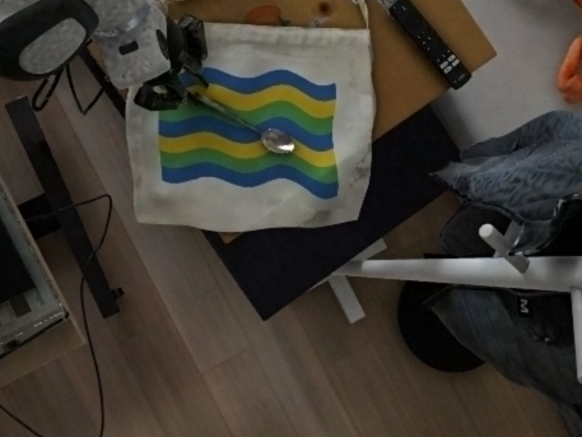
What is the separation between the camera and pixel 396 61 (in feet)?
3.216

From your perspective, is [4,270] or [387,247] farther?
[387,247]

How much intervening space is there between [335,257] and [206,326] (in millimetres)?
544

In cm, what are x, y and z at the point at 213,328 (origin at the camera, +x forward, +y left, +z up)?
(186.3, 21.2, -30.1)

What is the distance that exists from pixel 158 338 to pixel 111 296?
0.207 meters

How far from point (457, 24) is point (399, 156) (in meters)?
0.539

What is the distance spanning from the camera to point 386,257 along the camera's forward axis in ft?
6.330

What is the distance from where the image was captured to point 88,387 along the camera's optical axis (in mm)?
1817

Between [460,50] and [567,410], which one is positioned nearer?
[567,410]

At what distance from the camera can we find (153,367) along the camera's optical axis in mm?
1839

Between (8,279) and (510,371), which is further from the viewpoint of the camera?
(8,279)

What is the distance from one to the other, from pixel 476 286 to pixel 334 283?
970 millimetres

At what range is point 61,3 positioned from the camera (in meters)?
0.624

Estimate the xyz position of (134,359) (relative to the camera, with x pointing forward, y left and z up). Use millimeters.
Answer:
(1835, 420, -380)

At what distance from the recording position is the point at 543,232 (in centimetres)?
69.0

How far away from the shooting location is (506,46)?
155.5 cm

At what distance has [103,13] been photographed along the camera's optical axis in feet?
2.214
